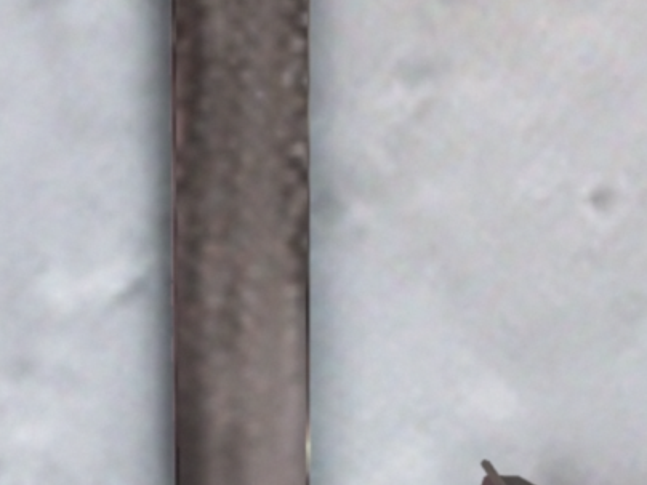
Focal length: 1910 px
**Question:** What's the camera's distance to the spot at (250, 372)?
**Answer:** 5.7 inches

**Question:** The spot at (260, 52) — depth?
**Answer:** 5.6 inches

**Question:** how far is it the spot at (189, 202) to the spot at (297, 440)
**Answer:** 0.8 inches

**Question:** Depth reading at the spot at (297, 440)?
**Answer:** 5.7 inches

